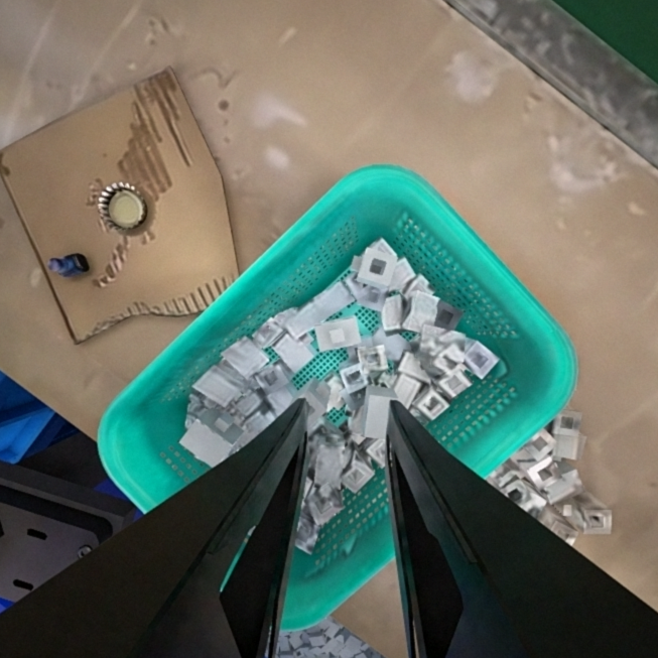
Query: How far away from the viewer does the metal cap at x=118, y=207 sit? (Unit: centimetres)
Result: Somewhere near 17.0 cm.
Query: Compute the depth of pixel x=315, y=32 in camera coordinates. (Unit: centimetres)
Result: It's 14.9 cm away.
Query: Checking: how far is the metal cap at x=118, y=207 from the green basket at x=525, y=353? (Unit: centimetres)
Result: 27.6 cm
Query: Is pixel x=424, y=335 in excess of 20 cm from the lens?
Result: nope
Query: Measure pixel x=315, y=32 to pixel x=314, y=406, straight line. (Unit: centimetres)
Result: Looks like 24.8 cm.
